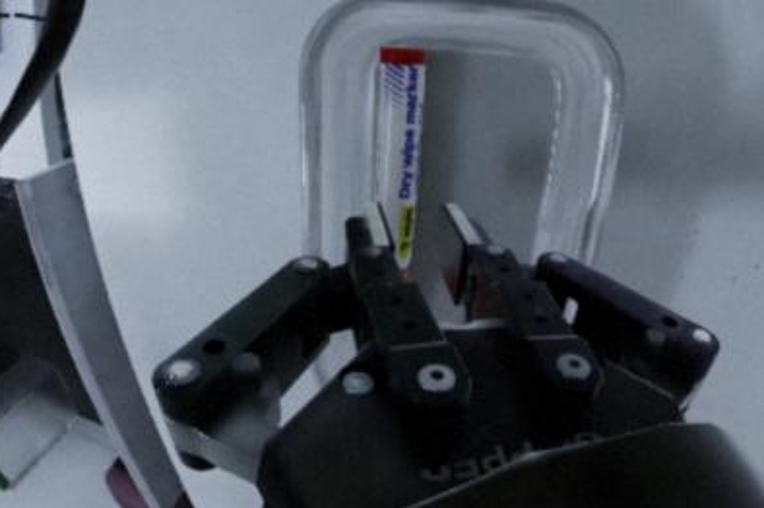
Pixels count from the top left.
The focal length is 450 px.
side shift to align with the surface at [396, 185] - 1 mm to the left
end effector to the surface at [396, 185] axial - 24 mm
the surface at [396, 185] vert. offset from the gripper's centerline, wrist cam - 8 mm up
